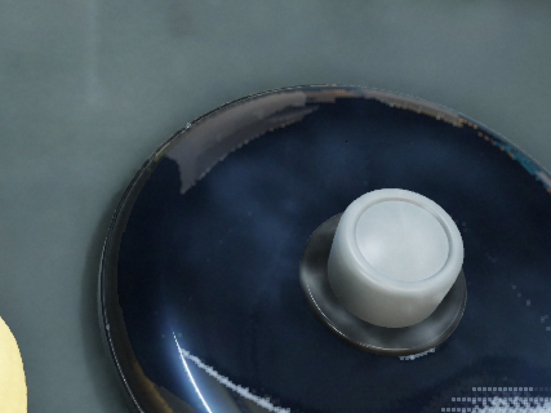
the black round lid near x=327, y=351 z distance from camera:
42.9 cm
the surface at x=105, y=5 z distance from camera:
48.6 cm
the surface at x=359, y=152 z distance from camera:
46.0 cm
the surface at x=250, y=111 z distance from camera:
46.4 cm
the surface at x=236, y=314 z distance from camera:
43.0 cm
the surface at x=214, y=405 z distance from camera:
41.8 cm
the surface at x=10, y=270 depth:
44.2 cm
